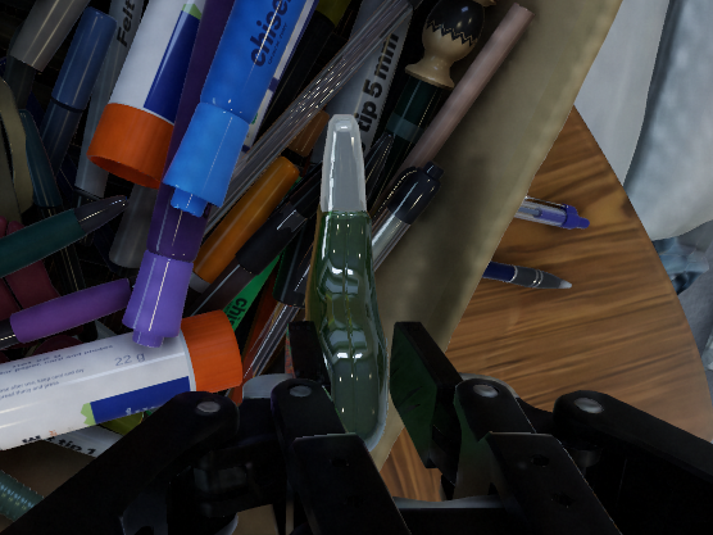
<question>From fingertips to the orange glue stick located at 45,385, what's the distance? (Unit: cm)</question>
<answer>roughly 9.1 cm</answer>
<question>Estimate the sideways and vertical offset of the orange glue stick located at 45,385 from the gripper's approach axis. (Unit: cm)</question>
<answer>left by 8.8 cm, down by 1.5 cm</answer>
